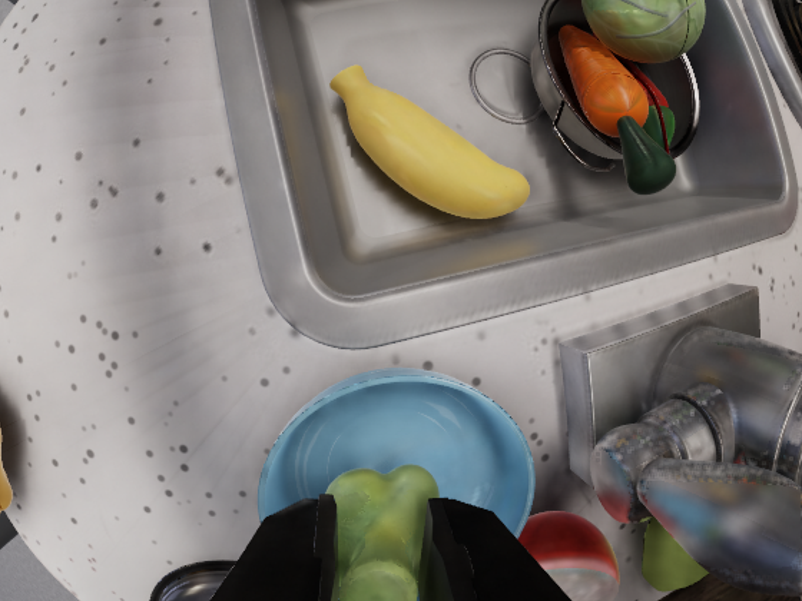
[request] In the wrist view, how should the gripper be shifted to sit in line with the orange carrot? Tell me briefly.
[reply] Just 9.8cm to the right and 10.7cm up.
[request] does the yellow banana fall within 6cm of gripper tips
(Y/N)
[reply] N
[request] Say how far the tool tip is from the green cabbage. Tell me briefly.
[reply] Close to 20.9cm.
